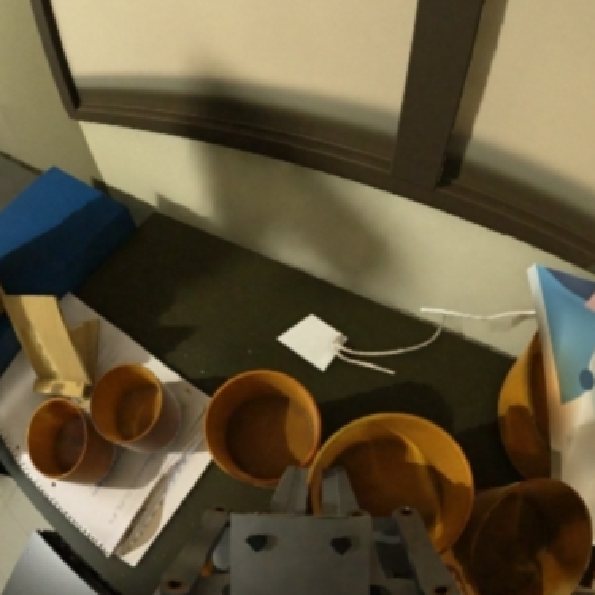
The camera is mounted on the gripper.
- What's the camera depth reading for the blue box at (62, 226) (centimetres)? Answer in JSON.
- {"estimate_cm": 47.5}
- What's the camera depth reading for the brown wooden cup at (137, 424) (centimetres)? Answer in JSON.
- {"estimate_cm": 33.4}
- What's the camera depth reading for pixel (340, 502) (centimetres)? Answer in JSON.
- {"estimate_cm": 13.7}
